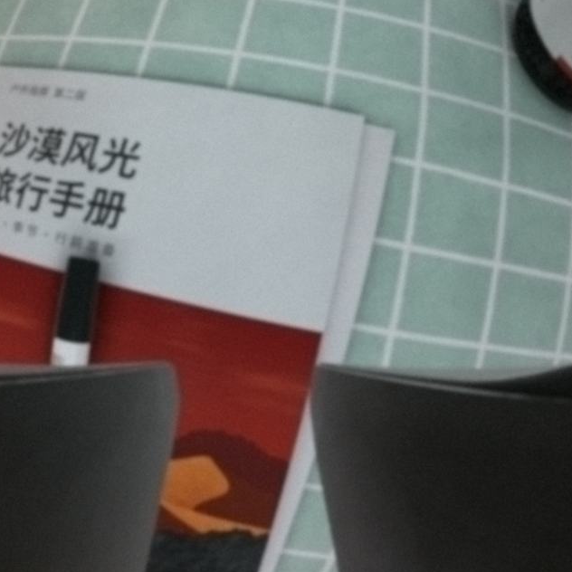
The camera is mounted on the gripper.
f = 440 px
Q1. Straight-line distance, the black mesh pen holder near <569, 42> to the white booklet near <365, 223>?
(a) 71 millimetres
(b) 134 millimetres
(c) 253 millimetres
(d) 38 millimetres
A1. b

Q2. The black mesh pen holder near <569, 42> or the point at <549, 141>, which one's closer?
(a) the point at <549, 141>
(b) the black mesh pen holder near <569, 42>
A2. b

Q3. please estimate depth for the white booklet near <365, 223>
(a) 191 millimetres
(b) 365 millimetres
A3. a

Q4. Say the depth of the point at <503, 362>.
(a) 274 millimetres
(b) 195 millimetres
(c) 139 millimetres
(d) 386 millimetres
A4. b

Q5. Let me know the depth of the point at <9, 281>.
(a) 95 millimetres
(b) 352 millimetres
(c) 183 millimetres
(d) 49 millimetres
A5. c

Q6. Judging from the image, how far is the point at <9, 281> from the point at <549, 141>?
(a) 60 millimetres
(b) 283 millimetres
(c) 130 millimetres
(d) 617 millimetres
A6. b

